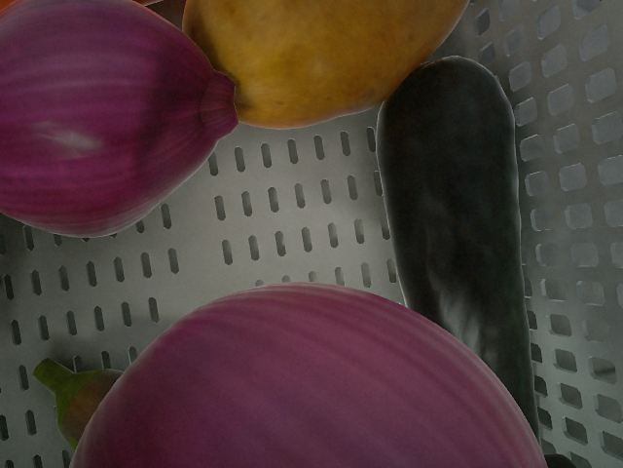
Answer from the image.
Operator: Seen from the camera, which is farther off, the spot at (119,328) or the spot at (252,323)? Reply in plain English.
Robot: Of the pair the spot at (119,328) and the spot at (252,323), the one farther out is the spot at (119,328).
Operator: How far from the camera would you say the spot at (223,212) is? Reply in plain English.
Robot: Measured from the camera, the spot at (223,212) is 194 mm away.
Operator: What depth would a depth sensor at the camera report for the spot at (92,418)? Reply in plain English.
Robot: The range from the camera to the spot at (92,418) is 75 mm.
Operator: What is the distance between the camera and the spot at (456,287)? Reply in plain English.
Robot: The distance from the camera to the spot at (456,287) comes out to 165 mm.
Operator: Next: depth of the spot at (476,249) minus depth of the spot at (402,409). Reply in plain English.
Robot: In this image, the spot at (476,249) is behind the spot at (402,409) by roughly 94 mm.
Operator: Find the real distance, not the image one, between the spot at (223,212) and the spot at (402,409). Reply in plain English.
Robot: The vector from the spot at (223,212) to the spot at (402,409) has a length of 136 mm.
